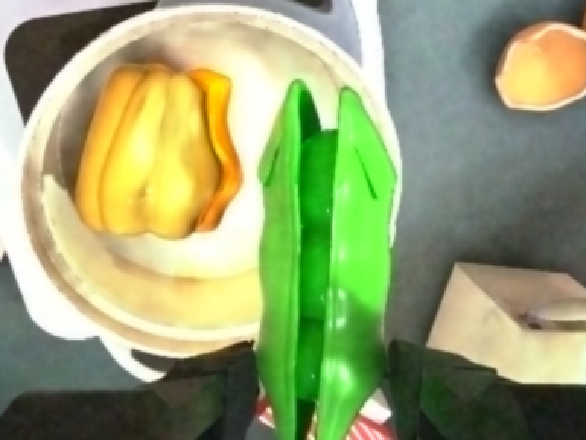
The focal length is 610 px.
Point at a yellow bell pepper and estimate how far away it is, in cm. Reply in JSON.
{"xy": [122, 194], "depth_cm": 18.0}
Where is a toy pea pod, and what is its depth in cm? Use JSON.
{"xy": [285, 276], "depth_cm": 14.5}
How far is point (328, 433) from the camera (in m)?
0.142
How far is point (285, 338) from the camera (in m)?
0.144
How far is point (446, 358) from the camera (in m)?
0.134
